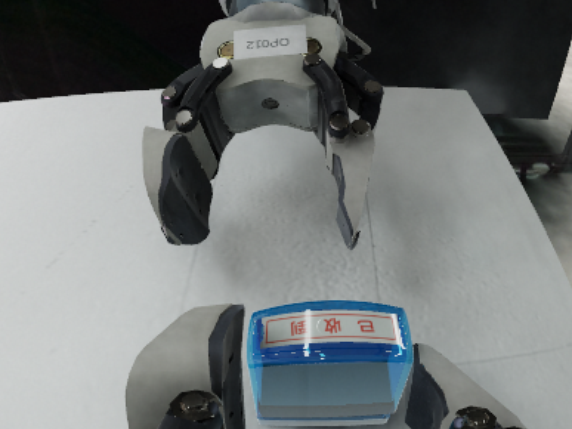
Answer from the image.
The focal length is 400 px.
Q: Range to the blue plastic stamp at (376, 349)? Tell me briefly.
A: Looking through the camera, the blue plastic stamp at (376, 349) is about 0.099 m away.
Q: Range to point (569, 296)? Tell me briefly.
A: Looking through the camera, point (569, 296) is about 0.169 m away.
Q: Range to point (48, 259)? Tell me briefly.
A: Looking through the camera, point (48, 259) is about 0.205 m away.
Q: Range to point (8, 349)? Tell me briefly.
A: Looking through the camera, point (8, 349) is about 0.163 m away.
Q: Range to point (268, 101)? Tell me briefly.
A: Looking through the camera, point (268, 101) is about 0.193 m away.
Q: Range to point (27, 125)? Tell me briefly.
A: Looking through the camera, point (27, 125) is about 0.316 m away.
